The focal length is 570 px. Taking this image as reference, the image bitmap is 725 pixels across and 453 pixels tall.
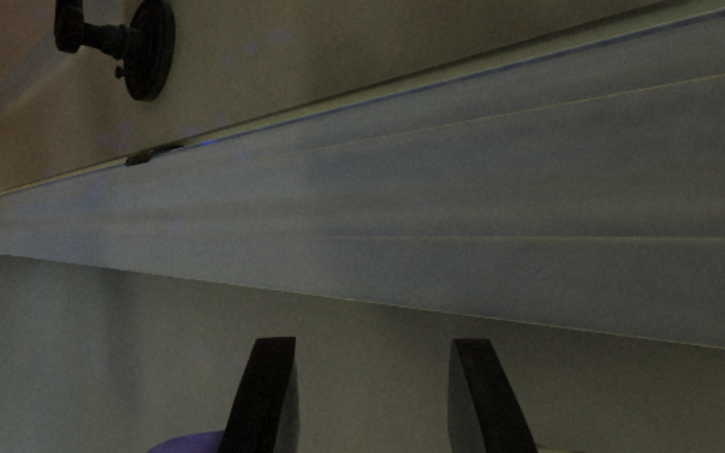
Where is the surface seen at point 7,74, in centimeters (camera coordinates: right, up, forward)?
(-44.5, 19.1, 71.0)

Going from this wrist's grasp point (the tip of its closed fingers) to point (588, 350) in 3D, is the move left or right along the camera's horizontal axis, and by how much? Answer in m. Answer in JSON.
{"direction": "right", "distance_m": 0.052}

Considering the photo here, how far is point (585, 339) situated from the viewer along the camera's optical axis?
136mm

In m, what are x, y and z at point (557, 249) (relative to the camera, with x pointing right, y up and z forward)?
(0.044, -0.005, 0.127)

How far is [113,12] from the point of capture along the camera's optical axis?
0.45 m

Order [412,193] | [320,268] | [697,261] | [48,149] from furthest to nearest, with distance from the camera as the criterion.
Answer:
[48,149], [320,268], [412,193], [697,261]

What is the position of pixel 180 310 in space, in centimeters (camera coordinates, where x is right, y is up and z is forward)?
(-9.6, -4.5, 30.0)

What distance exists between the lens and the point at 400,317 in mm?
182

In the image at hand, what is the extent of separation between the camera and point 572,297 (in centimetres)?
12.3

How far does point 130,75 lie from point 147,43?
0.02m

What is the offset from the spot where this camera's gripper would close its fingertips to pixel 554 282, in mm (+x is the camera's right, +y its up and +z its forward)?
(41, 18, 16)

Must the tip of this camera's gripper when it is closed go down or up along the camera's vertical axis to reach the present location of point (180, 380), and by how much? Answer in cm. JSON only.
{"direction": "down", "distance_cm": 4.9}

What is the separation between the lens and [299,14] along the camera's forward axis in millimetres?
239

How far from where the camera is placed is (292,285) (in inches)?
7.87

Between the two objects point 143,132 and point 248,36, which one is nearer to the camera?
point 248,36

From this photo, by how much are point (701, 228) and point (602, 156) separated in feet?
0.09

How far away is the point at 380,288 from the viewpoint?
6.59 inches

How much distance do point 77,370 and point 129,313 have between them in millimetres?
112

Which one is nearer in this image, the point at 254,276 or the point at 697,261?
the point at 697,261

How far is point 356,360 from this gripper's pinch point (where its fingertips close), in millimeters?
88

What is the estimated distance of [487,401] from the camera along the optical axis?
86 millimetres

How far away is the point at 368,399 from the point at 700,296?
11.4 centimetres

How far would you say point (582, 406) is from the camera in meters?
0.14

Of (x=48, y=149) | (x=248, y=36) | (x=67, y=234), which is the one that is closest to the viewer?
(x=248, y=36)

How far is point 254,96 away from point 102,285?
0.687 ft

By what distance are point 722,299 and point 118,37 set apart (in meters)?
0.34
